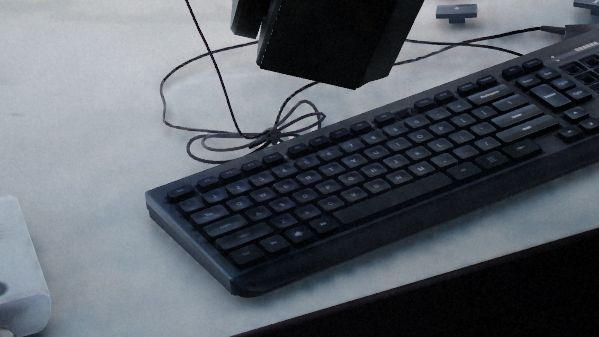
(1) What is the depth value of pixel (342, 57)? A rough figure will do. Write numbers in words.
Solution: One hundred fourteen centimetres.
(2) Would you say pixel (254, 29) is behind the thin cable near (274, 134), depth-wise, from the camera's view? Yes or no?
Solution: No.
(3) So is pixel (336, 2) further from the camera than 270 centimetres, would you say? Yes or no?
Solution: No.
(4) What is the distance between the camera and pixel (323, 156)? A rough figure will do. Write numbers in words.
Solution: One hundred thirty-nine centimetres.
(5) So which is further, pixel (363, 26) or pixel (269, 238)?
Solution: Pixel (269, 238).
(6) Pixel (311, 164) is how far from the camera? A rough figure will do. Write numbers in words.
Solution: One hundred thirty-eight centimetres.
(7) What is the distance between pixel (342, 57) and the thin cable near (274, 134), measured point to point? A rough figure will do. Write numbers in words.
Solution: Thirty centimetres.
